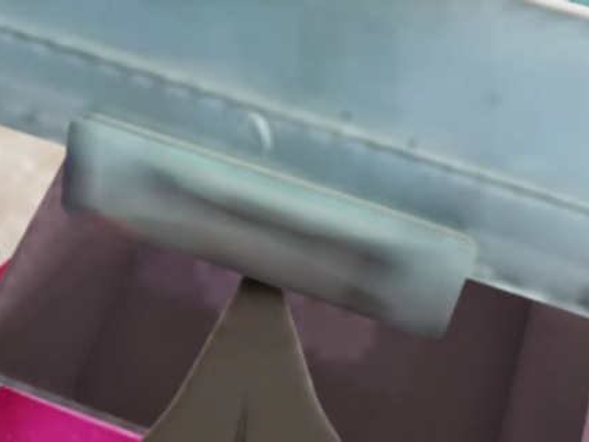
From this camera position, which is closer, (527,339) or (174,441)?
(174,441)

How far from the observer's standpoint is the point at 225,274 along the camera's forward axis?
25.9cm

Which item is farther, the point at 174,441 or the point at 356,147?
the point at 356,147

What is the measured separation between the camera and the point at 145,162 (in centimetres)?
10.0

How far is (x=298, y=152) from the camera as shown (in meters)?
0.099

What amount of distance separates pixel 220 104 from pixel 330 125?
0.015 meters

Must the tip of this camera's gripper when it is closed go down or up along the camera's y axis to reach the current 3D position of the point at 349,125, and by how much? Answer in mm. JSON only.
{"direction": "up", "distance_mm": 24}

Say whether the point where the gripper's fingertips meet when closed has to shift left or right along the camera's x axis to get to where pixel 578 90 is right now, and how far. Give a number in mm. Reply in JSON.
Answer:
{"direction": "right", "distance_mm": 39}

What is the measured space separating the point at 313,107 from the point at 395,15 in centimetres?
1.6

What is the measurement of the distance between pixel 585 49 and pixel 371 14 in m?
0.026

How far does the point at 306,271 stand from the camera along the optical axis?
0.328 feet

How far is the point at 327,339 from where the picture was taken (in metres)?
0.251

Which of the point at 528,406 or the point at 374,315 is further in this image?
the point at 528,406

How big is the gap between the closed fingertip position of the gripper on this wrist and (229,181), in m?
0.023

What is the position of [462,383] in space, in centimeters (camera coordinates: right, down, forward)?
(5.5, 5.3, 24.5)

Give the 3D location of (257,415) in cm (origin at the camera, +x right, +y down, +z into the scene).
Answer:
(-0.4, 1.9, 7.5)

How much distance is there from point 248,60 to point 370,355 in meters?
0.166

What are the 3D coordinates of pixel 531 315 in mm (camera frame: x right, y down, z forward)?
(79, 32, 250)

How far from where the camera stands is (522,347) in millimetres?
248

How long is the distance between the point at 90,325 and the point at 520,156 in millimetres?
180

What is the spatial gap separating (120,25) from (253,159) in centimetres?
2.5

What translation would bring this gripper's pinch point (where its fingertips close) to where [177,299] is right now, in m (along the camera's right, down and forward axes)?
(-0.035, 0.015, 0.143)

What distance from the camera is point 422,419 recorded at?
24.1 cm

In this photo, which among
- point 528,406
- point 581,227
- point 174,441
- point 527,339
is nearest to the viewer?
point 174,441

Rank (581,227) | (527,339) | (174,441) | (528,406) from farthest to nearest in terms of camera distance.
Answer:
1. (527,339)
2. (528,406)
3. (581,227)
4. (174,441)

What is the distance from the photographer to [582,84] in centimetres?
9.1

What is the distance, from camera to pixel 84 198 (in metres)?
0.104
